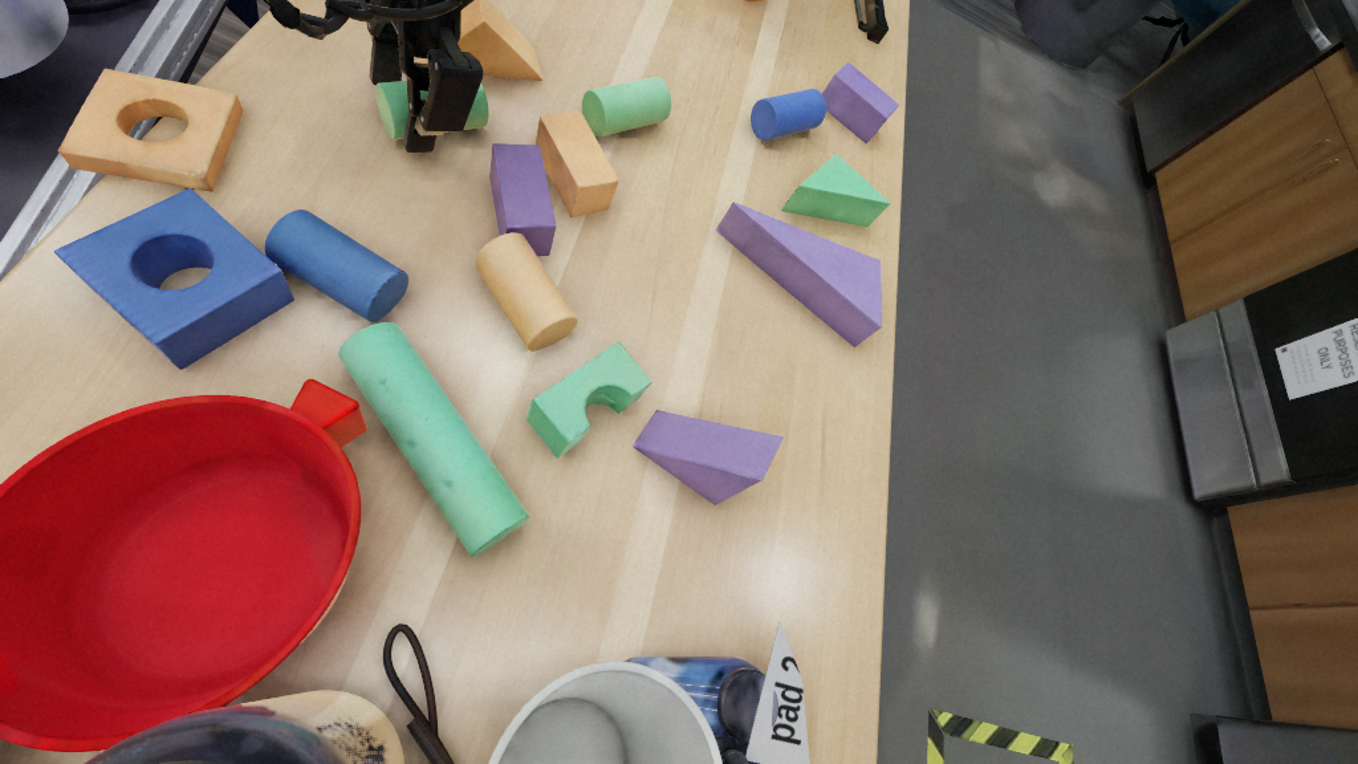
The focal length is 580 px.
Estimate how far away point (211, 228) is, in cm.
34.7
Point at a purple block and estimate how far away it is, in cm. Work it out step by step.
Location: (512, 199)
Opposite edges: (494, 204), (550, 194)
Span in pixels = √((550 − 494)² + (204 − 194)²) = 57 px
Real span ≈ 4.4 cm
Depth = focal length × real span ÷ span in pixels = 580 × 4.4 ÷ 57 = 44.8 cm
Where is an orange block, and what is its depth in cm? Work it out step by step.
Location: (568, 143)
Opposite edges: (549, 176), (600, 148)
Span in pixels = √((600 − 549)² + (176 − 148)²) = 58 px
Real span ≈ 5.1 cm
Depth = focal length × real span ÷ span in pixels = 580 × 5.1 ÷ 58 = 51.0 cm
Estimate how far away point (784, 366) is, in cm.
49.9
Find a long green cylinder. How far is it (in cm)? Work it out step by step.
Location: (472, 474)
Opposite edges: (362, 329), (502, 539)
Span in pixels = √((502 − 362)² + (539 − 329)²) = 252 px
Real span ≈ 15.4 cm
Depth = focal length × real span ÷ span in pixels = 580 × 15.4 ÷ 252 = 35.4 cm
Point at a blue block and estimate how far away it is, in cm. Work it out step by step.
Location: (239, 297)
Opposite edges: (130, 323), (225, 219)
Span in pixels = √((225 − 130)² + (323 − 219)²) = 141 px
Real span ≈ 7.9 cm
Depth = focal length × real span ÷ span in pixels = 580 × 7.9 ÷ 141 = 32.5 cm
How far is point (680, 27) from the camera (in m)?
0.64
